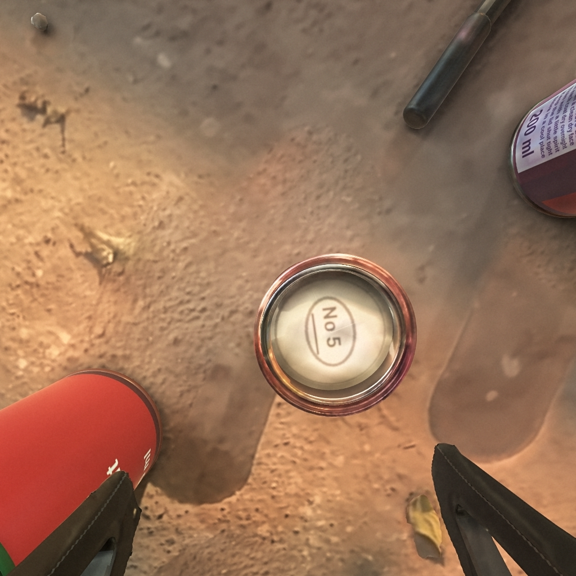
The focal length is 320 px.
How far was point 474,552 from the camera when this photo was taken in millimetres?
77

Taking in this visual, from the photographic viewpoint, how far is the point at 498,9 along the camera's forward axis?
189 millimetres

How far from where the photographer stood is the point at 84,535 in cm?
6.7

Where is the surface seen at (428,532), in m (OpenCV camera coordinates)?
(0.101, 0.176, 0.227)

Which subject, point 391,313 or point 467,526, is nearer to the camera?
point 467,526

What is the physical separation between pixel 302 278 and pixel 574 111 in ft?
0.54

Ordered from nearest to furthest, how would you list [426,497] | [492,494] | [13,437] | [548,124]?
[492,494], [13,437], [548,124], [426,497]

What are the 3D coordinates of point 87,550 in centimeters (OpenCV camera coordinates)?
(-4.3, 5.7, 6.8)

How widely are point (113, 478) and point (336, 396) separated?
0.10 metres

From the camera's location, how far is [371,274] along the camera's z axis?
0.486 ft

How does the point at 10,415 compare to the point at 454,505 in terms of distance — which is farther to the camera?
the point at 10,415

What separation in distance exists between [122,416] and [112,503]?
0.411 ft

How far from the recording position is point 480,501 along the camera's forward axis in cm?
7.1

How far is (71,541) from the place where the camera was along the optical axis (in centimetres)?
6.5

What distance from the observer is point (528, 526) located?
0.201 feet

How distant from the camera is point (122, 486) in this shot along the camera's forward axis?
0.08m

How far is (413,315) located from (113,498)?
13.3cm
